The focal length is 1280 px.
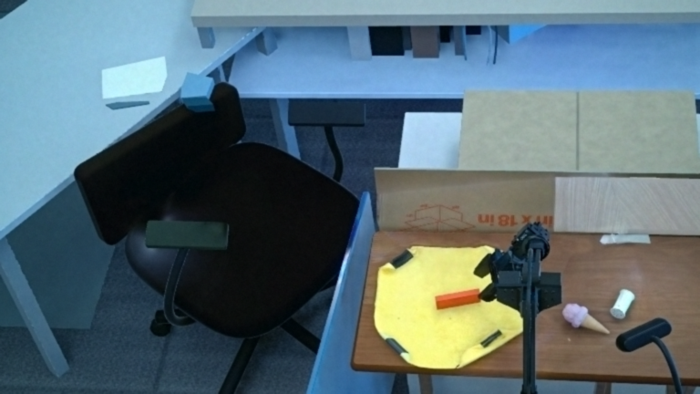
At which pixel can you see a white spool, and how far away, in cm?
(621, 308), 241.7 cm

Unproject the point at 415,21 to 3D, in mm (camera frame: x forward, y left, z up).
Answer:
(3041, -155, 418)

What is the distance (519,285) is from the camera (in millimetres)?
2084

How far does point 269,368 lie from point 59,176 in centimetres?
75.0

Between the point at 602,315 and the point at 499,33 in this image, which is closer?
the point at 602,315

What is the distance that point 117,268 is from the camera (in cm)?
357.8

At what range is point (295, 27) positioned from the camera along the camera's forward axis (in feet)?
11.378

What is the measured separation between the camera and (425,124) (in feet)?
9.814

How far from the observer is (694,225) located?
2526 mm

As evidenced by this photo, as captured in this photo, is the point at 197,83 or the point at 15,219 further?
the point at 197,83

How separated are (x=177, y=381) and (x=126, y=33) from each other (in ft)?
2.979

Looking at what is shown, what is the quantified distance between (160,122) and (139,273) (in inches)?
14.08

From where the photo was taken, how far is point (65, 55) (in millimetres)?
3260

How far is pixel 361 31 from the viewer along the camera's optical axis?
10.736ft

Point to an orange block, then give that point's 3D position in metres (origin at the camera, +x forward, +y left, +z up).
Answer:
(441, 305), at (2.482, -0.178, -0.210)

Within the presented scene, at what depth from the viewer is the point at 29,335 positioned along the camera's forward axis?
3.457 m

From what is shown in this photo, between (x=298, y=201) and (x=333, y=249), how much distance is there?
178 millimetres

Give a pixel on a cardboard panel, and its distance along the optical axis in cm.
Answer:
(606, 202), 251.6 cm

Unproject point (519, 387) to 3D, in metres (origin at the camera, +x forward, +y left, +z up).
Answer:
(3.032, -0.401, -0.451)
